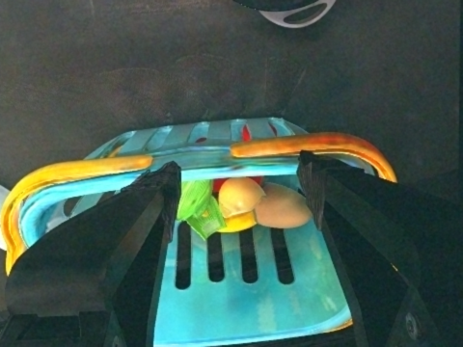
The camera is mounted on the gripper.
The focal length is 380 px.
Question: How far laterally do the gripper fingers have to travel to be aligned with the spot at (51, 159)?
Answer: 6.4 in to the left

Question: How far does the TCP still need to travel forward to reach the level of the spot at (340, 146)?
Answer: approximately 2.4 in

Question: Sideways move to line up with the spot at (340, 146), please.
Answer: 2.5 in to the right

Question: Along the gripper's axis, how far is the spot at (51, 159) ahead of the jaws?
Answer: approximately 7.3 in

